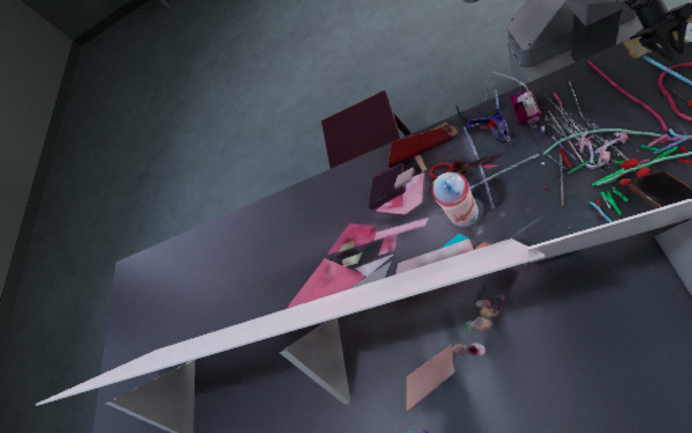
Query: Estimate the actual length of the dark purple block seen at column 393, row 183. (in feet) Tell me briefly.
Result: 0.5 feet end to end.
